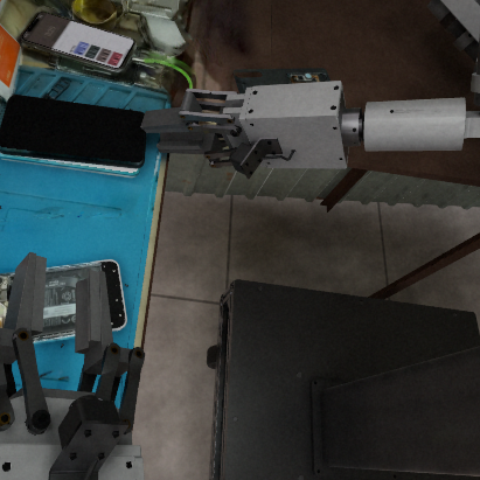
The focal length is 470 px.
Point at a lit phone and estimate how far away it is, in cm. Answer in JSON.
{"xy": [95, 53], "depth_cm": 59.5}
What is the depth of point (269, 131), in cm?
45.9
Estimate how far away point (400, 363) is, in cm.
102.8
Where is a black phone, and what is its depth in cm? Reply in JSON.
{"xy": [70, 139], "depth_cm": 53.4}
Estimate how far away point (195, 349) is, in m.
1.36
